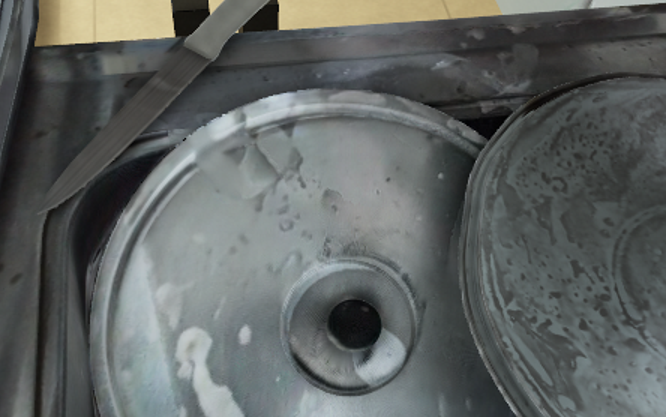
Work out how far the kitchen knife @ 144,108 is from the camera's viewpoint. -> 49.7 centimetres
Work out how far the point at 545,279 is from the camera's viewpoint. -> 46.3 centimetres
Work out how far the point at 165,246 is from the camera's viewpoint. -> 47.8 centimetres
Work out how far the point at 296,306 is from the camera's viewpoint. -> 47.9 centimetres
